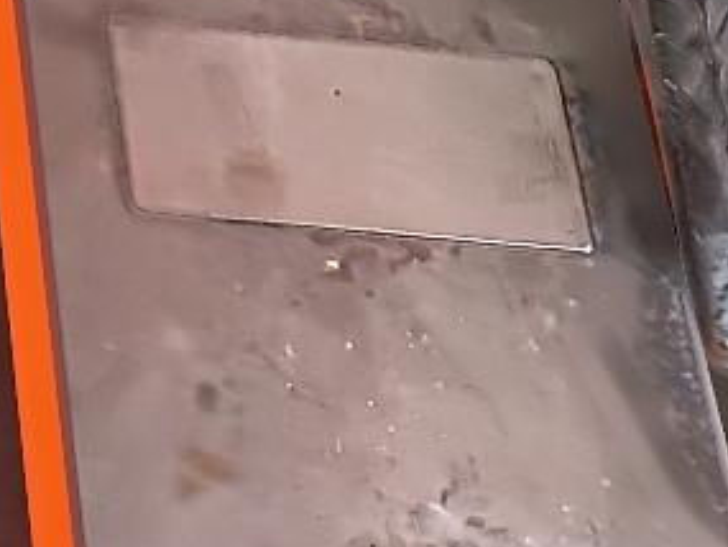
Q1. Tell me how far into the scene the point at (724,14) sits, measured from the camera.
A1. 3.89 m

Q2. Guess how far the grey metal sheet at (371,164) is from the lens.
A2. 3.93 m

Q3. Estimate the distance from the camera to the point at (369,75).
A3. 4.01 m

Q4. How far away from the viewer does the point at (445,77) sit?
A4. 4.03 m

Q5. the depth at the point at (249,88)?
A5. 3.96 m

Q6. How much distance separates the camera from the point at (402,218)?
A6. 3.89 m

